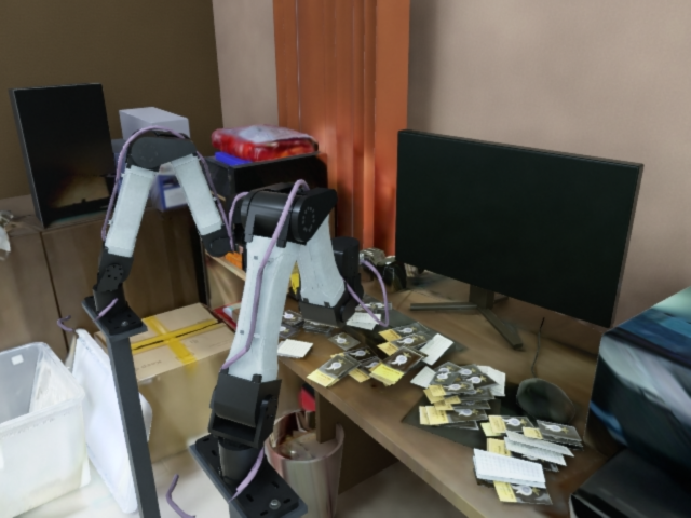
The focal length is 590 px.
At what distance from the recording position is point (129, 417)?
1396mm

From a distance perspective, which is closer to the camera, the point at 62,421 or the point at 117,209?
the point at 117,209

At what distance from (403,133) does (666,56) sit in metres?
0.500

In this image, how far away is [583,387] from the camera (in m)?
1.052

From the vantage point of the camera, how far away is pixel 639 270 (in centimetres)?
119.8

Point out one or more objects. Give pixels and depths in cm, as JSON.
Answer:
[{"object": "black monitor", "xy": [498, 213], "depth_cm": 115.4}, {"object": "yellow card", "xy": [531, 433], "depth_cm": 91.4}, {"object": "black rectangular panel", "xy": [58, 137], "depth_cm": 179.7}, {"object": "black mouse", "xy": [532, 396], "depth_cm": 98.4}]

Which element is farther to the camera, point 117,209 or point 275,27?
point 275,27

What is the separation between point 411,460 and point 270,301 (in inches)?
13.02

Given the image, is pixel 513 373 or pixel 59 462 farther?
pixel 59 462

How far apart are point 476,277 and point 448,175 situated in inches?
8.68

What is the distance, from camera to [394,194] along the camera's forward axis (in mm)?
1596

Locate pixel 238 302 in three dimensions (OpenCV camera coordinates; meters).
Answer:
(-0.408, 0.166, 2.253)

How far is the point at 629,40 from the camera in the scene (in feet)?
3.624

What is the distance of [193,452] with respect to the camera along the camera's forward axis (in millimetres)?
899

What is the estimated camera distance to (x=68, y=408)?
1636 millimetres

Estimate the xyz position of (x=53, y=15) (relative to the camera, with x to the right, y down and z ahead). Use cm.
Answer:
(-102.3, -85.2, 207.6)

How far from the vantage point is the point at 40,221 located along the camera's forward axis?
191.7 centimetres

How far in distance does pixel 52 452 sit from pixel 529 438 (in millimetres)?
1357
